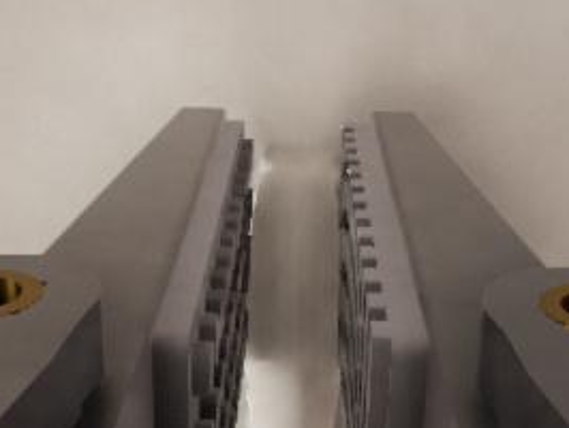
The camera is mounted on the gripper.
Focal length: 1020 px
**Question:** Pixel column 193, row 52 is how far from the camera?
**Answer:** Looks like 4.7 inches.

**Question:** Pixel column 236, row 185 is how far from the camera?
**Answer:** Looks like 3.5 inches.

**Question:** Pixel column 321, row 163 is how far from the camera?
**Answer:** Looks like 4.4 inches.

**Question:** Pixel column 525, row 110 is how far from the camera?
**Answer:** Looks like 4.8 inches.

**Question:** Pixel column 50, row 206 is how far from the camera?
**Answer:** Looks like 4.8 inches.

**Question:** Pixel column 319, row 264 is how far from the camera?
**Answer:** Looks like 4.0 inches.

